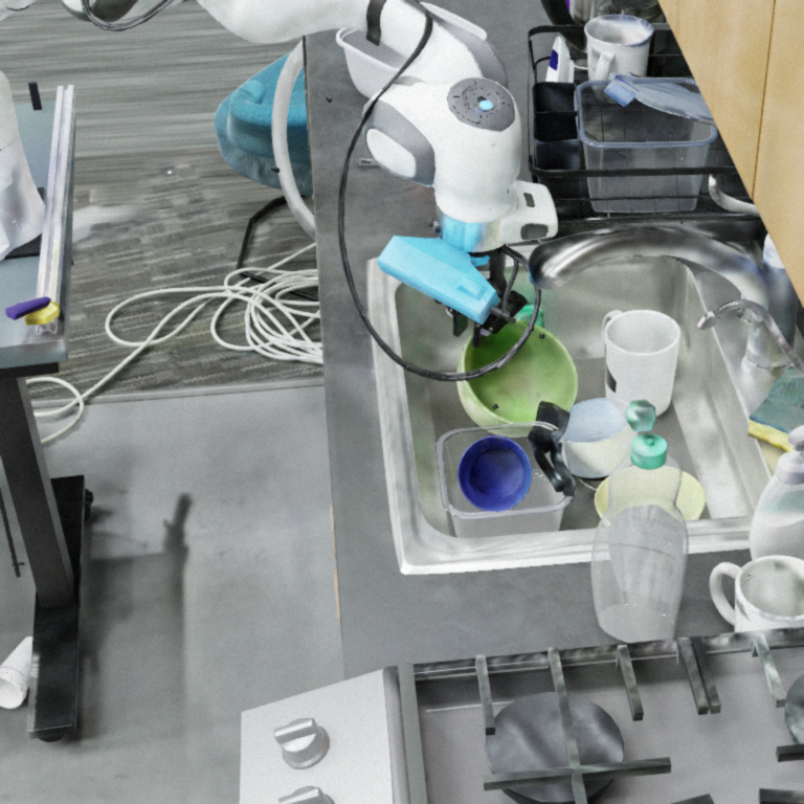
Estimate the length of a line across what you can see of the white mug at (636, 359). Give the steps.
True size ≈ 8.5 cm
Endpoints: (605, 355), (676, 366)
Size in the image = sqrt((676 - 605)^2 + (366 - 355)^2) = 72 px
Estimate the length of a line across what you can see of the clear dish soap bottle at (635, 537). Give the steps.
True size ≈ 8.3 cm
Endpoints: (595, 531), (688, 545)
Size in the image = sqrt((688 - 595)^2 + (545 - 531)^2) = 94 px
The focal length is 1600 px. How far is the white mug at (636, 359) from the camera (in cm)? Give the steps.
Distance from the camera = focal length * true size / size in the image = 1600 * 8.5 / 72 = 188.9 cm
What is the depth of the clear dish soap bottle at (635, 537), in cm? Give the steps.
Distance from the camera = focal length * true size / size in the image = 1600 * 8.3 / 94 = 141.3 cm
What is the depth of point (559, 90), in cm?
199.4
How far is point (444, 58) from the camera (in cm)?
170.0
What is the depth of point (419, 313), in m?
1.994
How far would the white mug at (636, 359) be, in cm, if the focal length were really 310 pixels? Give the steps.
Distance from the camera = focal length * true size / size in the image = 310 * 8.5 / 72 = 36.6 cm
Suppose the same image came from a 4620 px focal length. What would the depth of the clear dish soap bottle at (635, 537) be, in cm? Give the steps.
Distance from the camera = focal length * true size / size in the image = 4620 * 8.3 / 94 = 407.9 cm
